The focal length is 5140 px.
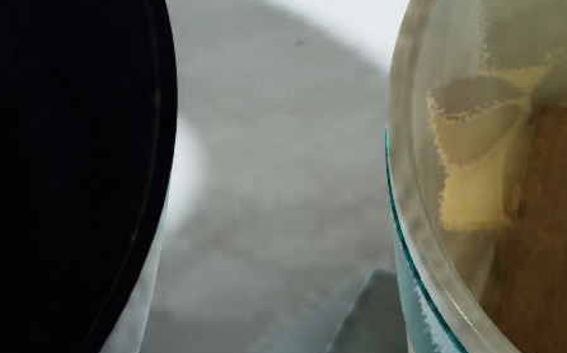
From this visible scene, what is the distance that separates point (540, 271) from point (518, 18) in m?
0.029

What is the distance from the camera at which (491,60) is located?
23.00 inches

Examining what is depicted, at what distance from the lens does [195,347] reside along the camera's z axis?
0.645 m

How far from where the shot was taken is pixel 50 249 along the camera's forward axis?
59.1 cm

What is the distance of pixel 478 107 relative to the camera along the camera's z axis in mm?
585

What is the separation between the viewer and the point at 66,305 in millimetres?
585

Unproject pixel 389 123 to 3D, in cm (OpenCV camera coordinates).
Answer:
(1.1, -0.6, 54.8)

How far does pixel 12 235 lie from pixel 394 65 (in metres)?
0.065

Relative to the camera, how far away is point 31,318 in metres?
0.592

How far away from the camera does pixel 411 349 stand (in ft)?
1.839

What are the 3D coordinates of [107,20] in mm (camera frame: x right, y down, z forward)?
(-20, -17, 574)

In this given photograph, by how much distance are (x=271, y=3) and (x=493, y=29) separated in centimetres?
10.9

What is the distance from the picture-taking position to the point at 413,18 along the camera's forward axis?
0.558m

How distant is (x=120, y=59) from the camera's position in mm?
572

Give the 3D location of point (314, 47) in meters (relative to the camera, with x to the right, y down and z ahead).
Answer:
(0.004, -0.017, 0.681)
